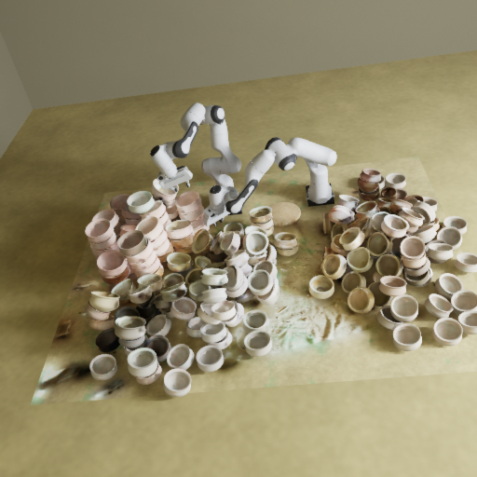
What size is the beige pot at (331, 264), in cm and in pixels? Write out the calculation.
True span ≈ 14.4 cm
Edge pixels: (334, 254), (334, 279)
Span in the image = 279 - 254 = 25 px
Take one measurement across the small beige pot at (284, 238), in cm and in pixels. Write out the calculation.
True span ≈ 12.2 cm
Edge pixels: (275, 240), (296, 240)
Span in the image = 296 - 275 = 21 px
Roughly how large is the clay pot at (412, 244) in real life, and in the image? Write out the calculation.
True span ≈ 12.7 cm
Edge pixels: (400, 247), (425, 247)
Span in the image = 425 - 400 = 25 px
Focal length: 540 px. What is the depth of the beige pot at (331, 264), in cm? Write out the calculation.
Depth = focal length * true span / span in the image = 540 * 14.4 / 25 = 311.0 cm
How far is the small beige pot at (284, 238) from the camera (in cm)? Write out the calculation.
Depth = focal length * true span / span in the image = 540 * 12.2 / 21 = 313.7 cm
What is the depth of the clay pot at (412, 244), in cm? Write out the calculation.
Depth = focal length * true span / span in the image = 540 * 12.7 / 25 = 274.3 cm
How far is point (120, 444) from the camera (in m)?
2.43
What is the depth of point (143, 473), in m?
2.31
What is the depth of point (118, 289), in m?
3.05
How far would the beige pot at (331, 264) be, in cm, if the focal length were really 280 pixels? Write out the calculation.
Depth = focal length * true span / span in the image = 280 * 14.4 / 25 = 161.3 cm
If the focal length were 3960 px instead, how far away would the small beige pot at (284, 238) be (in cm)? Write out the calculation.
Depth = focal length * true span / span in the image = 3960 * 12.2 / 21 = 2300.6 cm
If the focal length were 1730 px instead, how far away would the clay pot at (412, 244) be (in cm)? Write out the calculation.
Depth = focal length * true span / span in the image = 1730 * 12.7 / 25 = 878.8 cm
